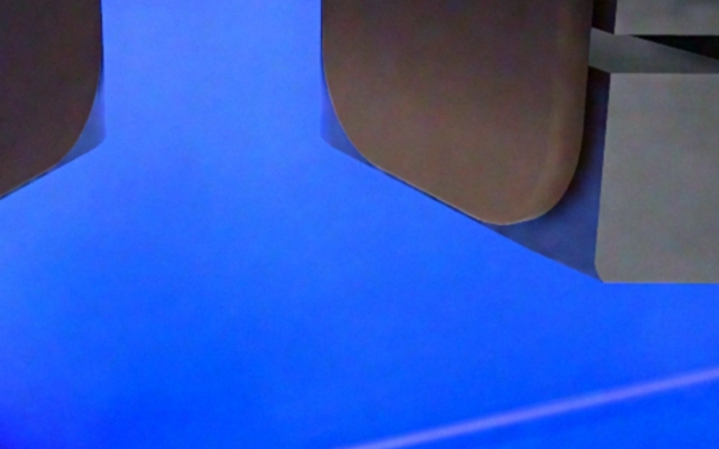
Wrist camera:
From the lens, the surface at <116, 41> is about 18.0 cm away.
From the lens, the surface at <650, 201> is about 10.9 cm away.
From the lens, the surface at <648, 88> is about 10.6 cm away.
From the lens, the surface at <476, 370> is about 20.5 cm away.
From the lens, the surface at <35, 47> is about 12.1 cm away.
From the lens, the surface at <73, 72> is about 12.7 cm away.
